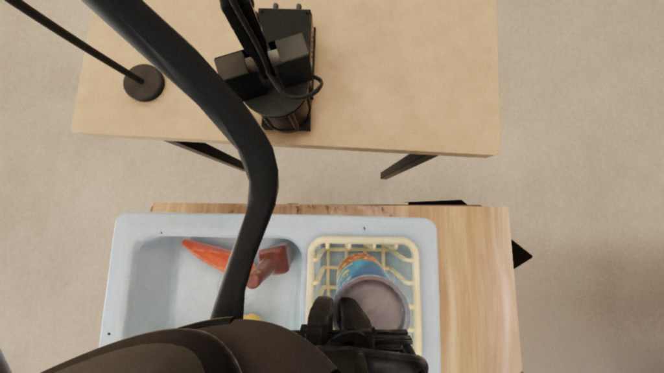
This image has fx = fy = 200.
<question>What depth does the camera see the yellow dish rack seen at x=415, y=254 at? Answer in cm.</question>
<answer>22.6 cm</answer>
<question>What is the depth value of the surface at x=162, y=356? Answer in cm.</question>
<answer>1.6 cm</answer>
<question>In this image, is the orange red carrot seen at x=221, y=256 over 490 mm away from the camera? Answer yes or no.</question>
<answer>no</answer>
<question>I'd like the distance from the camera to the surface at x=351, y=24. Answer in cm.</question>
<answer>38.8 cm</answer>
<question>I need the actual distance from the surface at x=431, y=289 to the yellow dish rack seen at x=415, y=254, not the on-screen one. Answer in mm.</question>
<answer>48 mm</answer>
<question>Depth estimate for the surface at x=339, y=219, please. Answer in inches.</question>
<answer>9.4 in</answer>
